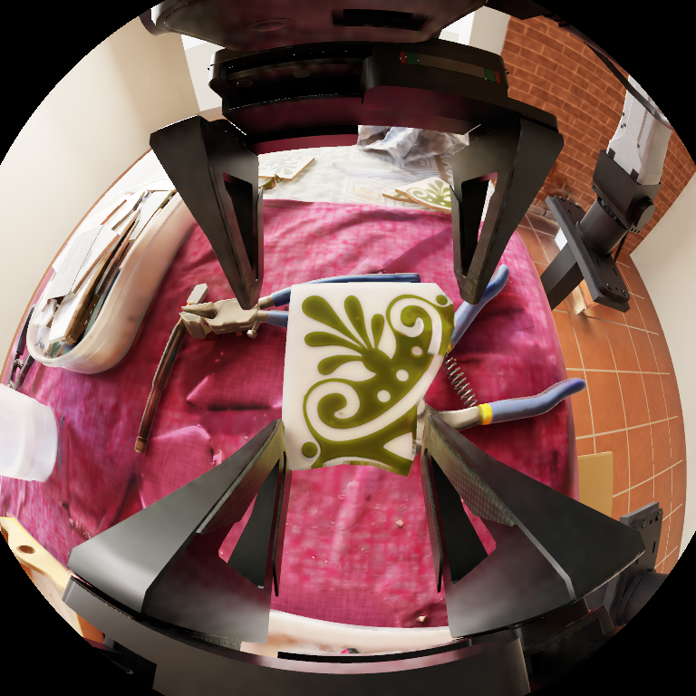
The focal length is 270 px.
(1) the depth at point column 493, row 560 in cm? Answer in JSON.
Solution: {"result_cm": 3.9}
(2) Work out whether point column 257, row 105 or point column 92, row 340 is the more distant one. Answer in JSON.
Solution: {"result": "point column 92, row 340"}
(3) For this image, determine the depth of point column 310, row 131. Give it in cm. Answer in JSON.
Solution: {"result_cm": 9.3}
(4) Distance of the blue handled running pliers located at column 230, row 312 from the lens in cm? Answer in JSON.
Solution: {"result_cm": 18.8}
